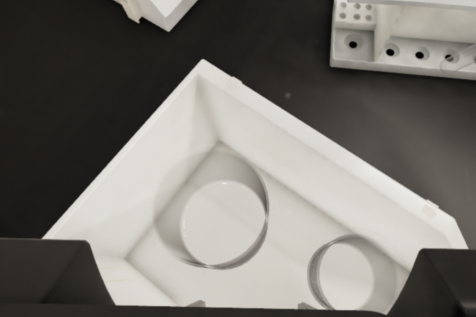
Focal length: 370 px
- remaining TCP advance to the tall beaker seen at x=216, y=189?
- 15.8 cm.
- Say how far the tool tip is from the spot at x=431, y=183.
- 22.7 cm.
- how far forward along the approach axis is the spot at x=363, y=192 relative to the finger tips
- 7.7 cm.
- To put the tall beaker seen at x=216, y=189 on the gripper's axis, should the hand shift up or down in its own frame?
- Down.
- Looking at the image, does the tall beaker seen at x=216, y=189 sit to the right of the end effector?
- No.
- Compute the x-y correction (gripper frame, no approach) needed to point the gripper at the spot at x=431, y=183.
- 15.0 cm right / 4.3 cm down.
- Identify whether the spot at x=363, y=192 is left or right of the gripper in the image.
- Right.
